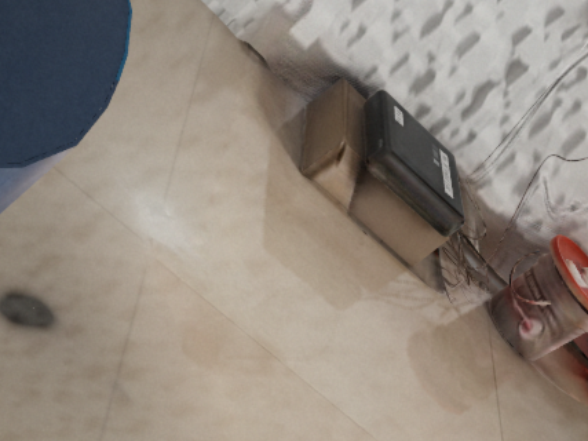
- the black electronic box near (415, 172) camera depth (metres): 1.7
- farther from viewpoint the tub near (540, 302) vs the surface at (28, 161): tub near (540, 302)
- the surface at (98, 57) z distance from camera (metres): 0.9
- true distance the tub near (540, 302) to the black electronic box near (415, 172) (metres): 0.3
- camera depth of the surface at (30, 19) (metres): 0.8
- spatial distance the surface at (579, 257) to the surface at (354, 172) (metres): 0.5
